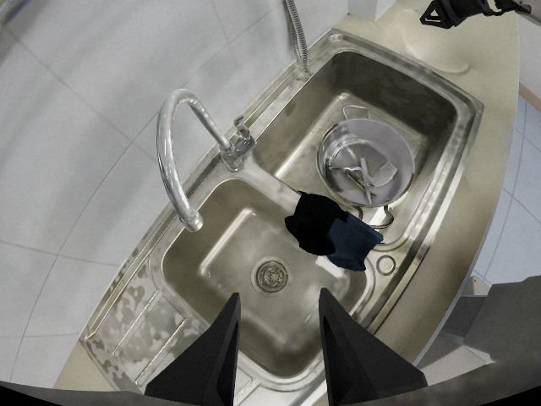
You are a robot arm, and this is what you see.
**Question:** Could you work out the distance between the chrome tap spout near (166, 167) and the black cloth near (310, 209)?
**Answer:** 30.0 centimetres

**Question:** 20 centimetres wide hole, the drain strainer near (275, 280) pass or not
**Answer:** yes

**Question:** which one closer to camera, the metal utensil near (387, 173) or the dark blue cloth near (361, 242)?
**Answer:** the dark blue cloth

